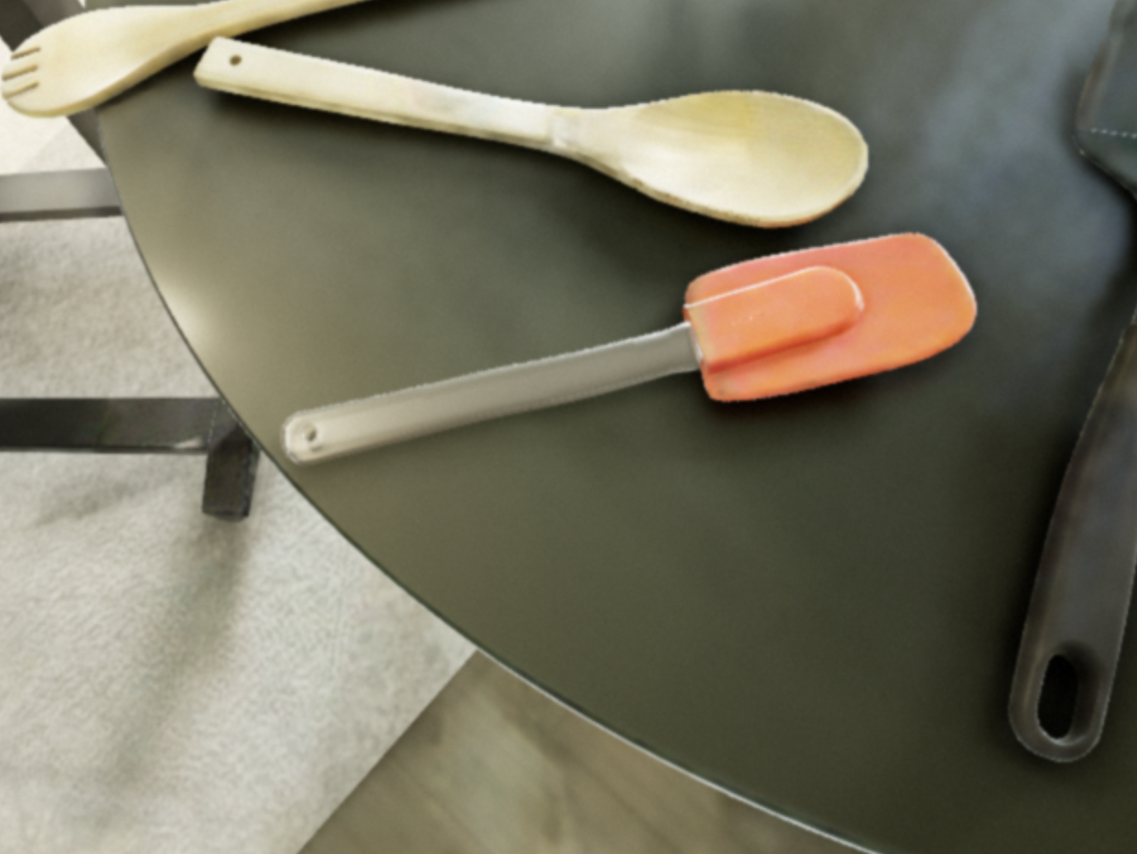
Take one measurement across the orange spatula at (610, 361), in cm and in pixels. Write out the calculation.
True size: about 25.8 cm
Edges: (281, 435), (967, 282)
Apparent size = sqrt((967 - 281)^2 + (435 - 282)^2) = 703 px
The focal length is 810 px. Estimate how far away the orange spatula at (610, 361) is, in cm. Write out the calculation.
Depth = focal length * true size / apparent size = 810 * 25.8 / 703 = 29.7 cm
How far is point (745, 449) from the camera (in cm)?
29.7
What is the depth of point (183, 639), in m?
1.15
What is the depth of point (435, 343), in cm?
33.4
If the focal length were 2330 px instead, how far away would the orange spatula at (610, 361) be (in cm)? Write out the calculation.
Depth = focal length * true size / apparent size = 2330 * 25.8 / 703 = 85.5 cm
